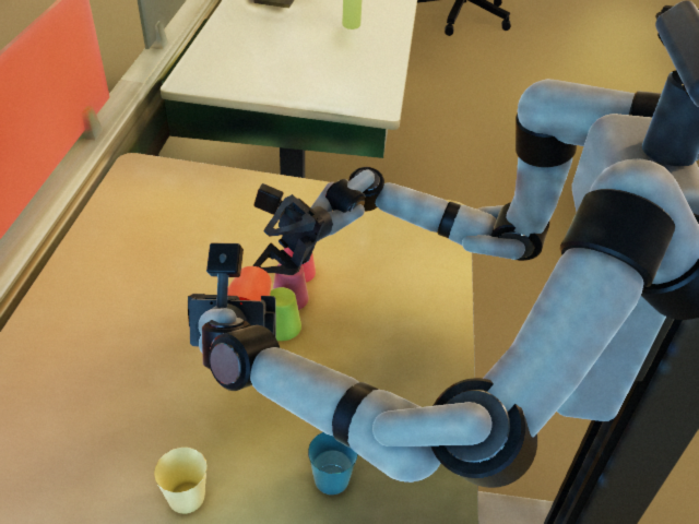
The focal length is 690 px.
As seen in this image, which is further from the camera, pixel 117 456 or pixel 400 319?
pixel 400 319

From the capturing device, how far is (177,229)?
155.6 cm

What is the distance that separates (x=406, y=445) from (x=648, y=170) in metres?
0.333

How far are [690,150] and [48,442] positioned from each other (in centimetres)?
103.5

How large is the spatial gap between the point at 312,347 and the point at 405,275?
0.925 ft

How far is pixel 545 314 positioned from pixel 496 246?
55.4 cm

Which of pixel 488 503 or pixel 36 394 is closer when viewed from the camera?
pixel 36 394

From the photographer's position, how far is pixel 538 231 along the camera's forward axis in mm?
1140

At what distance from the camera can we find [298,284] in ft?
4.433

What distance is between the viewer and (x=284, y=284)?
4.409 feet

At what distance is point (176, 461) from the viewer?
1058 millimetres

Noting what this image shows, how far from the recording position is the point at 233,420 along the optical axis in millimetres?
1184

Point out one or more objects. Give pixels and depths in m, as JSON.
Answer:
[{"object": "yellow plastic cup", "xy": [173, 467], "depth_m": 1.061}]

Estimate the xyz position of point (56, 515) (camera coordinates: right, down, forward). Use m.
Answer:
(-0.442, 0.383, 1.044)

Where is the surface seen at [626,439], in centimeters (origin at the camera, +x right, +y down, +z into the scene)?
(42.9, 27.5, 107.4)

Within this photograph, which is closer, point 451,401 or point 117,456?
point 451,401

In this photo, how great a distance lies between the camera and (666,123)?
0.753 meters

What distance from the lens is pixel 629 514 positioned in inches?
47.70
